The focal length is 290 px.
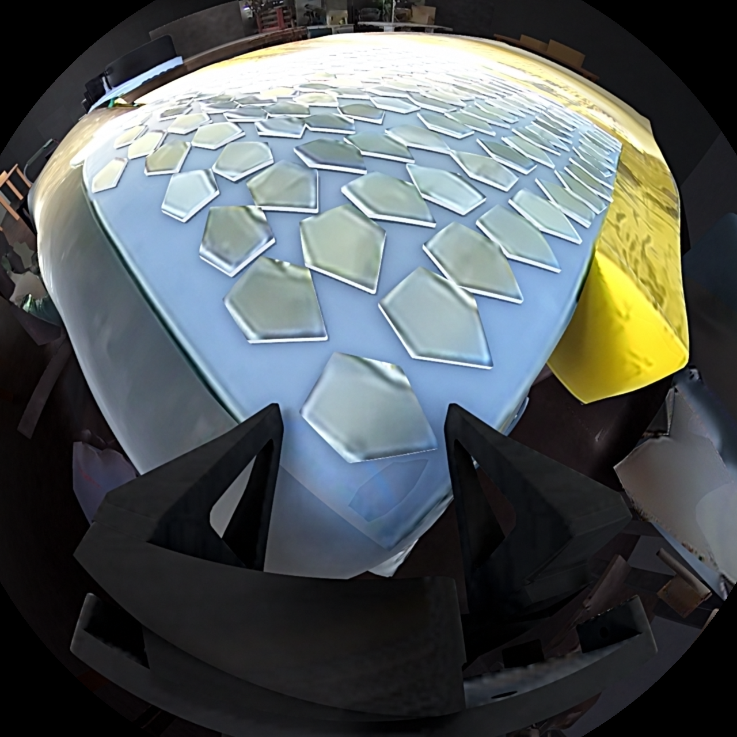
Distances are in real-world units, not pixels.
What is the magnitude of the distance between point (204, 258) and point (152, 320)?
1.84 inches

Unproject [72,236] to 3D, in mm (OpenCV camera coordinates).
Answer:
(-261, -116, 143)

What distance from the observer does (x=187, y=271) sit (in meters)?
0.140

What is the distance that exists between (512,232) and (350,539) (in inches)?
7.15

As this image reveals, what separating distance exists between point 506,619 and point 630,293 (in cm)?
22.0

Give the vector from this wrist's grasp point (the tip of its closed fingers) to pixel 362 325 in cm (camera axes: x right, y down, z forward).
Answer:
(-0.1, -3.9, 1.5)

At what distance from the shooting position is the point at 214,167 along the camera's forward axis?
0.151m

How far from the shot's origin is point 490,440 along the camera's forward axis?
75mm

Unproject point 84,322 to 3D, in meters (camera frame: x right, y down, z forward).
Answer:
(-0.192, -0.031, 0.131)

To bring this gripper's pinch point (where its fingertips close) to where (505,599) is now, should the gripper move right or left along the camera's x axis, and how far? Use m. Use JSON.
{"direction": "right", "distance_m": 0.037}

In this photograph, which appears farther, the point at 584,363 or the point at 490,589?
the point at 584,363

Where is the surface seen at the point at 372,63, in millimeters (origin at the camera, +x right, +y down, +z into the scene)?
(6, -522, 307)

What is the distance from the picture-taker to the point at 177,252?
14.3 cm

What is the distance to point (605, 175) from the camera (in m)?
0.202

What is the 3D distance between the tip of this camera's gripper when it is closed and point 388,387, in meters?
0.016

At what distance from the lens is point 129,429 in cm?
12.2

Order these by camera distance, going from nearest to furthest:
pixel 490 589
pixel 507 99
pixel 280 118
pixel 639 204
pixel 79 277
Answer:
1. pixel 490 589
2. pixel 79 277
3. pixel 280 118
4. pixel 639 204
5. pixel 507 99

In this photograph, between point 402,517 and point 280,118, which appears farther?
point 280,118

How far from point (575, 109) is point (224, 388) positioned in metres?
0.788

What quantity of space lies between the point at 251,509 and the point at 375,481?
0.050 meters

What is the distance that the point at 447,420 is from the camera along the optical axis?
0.371 ft

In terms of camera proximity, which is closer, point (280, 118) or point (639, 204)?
point (280, 118)

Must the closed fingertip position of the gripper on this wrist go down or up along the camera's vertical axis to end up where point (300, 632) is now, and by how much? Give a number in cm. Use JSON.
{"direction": "down", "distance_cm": 1.7}

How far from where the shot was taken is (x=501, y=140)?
204mm

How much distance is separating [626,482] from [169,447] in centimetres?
99.0

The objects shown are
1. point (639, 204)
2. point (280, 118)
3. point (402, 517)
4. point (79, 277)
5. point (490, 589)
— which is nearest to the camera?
point (490, 589)

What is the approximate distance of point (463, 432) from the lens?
3.70 inches
